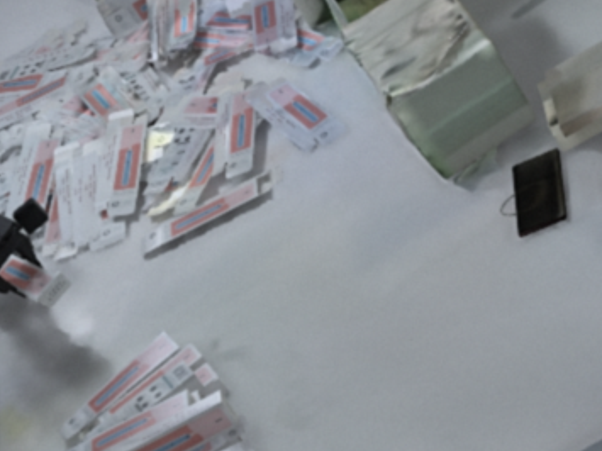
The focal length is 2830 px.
Q: What's the distance to point (199, 214) from the camera position?
(A) 9.29 metres (B) 2.04 metres (C) 4.35 metres
A: C
Q: point (82, 29) or point (155, 356) nearer to camera
(A) point (82, 29) (B) point (155, 356)
A: B
Q: Depth of point (553, 158) from the viewer?
(A) 6.24 metres (B) 3.98 metres
A: B
Q: Check: point (202, 109) nearer than 2.1 metres to camera?
(A) No (B) Yes
A: A
Q: Estimate the camera's range to point (38, 107).
(A) 8.04 metres (B) 1.77 metres (C) 4.85 metres (D) 2.93 metres
A: C
Q: Tell me the distance between point (553, 158) and point (155, 356).
(A) 0.45 metres (B) 0.64 metres
A: B
Q: camera to point (116, 226) distance pls
(A) 8.79 metres (B) 4.46 metres
A: B
